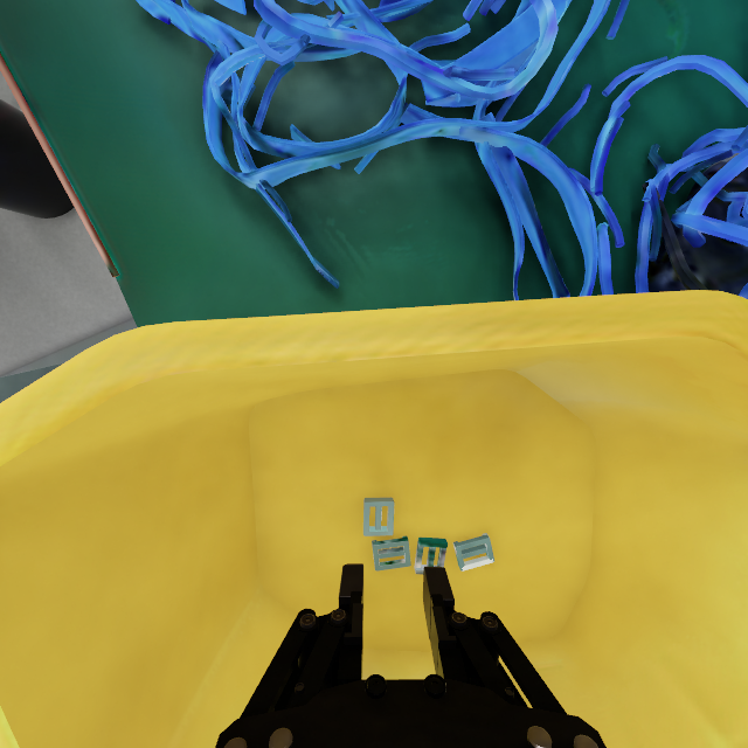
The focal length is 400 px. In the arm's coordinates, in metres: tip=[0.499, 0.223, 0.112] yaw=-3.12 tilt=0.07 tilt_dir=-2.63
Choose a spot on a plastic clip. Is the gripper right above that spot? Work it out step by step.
Plastic clip: pixel (382, 531)
Going straight down, the gripper lands at: (381, 509)
Offset right in the image ≈ 0.001 m
Offset up in the image ≈ -0.010 m
Image right, in the arm's axes = (cos(yaw), sin(yaw)) = (cos(-3.12), sin(-3.12)) = (-1.000, -0.022)
Image up, in the arm's axes = (-sin(yaw), cos(yaw)) = (0.022, -1.000)
Move = offset right × image right + offset up × image up = 0.001 × (-1.000, -0.022) + (-0.010) × (0.022, -1.000) = (-0.001, 0.010) m
New position = tip + move = (0.499, 0.223) + (-0.001, 0.010) = (0.498, 0.233) m
Length of the move = √((-0.001)² + 0.010²) = 0.010 m
Lined up (within 0.02 m)? 0.010 < 0.02, so yes
